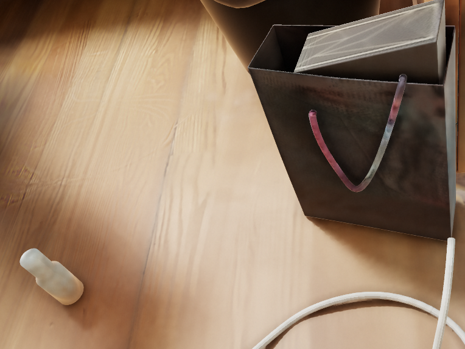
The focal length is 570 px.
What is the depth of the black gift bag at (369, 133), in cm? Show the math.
Real size ≈ 15.4 cm
Endpoints: (272, 133), (455, 133)
Size in pixels = 455 - 272 = 183 px
Distance = focal length × real size / size in pixels = 570 × 15.4 / 183 = 48.0 cm
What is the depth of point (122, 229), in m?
0.634
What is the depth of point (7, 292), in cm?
61.0
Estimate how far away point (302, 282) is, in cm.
55.1
